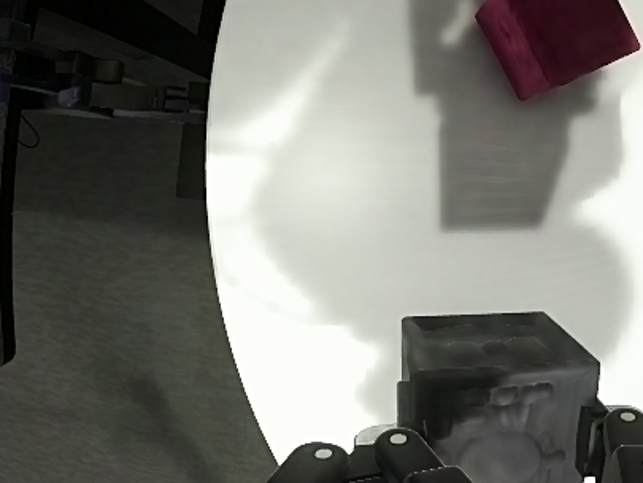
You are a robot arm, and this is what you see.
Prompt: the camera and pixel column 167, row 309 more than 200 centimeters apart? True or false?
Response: False.

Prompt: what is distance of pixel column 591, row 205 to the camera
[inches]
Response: 10.0 inches.

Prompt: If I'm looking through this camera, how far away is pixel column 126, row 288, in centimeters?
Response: 109.9 centimeters.

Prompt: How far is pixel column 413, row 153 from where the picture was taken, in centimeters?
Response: 26.1 centimeters.

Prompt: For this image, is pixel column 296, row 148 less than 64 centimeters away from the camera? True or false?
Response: True.

